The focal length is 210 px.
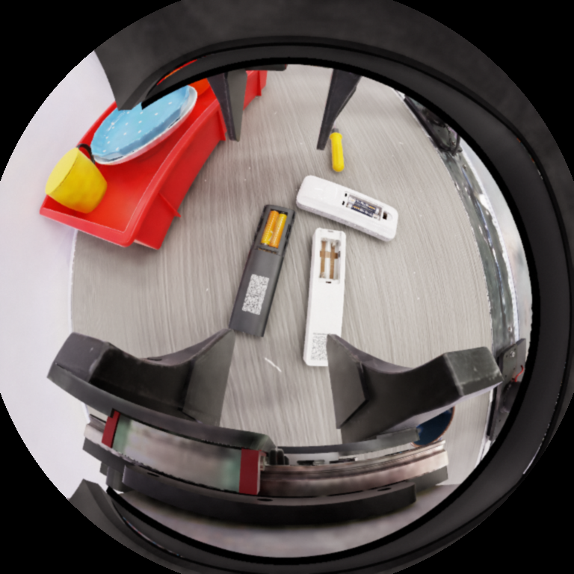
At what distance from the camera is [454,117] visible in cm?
0.8

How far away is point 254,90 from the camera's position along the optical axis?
10.56 inches

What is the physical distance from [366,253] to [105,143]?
47.4 cm

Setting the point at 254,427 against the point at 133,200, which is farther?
the point at 133,200

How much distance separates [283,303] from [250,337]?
5.3 cm

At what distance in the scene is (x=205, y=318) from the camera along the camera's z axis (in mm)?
228

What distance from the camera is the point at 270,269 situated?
0.224 metres

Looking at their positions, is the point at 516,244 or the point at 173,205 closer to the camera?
the point at 173,205

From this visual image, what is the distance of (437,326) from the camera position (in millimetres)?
238

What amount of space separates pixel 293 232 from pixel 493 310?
0.377m

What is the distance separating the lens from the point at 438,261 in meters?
0.252

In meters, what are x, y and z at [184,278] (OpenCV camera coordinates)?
(-0.123, -0.010, 0.234)

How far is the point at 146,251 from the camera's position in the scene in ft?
0.775

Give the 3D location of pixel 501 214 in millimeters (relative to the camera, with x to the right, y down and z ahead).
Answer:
(497, -168, 283)

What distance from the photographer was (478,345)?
0.237 metres

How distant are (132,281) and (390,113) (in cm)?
56.1

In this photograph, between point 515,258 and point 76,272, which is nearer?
point 76,272
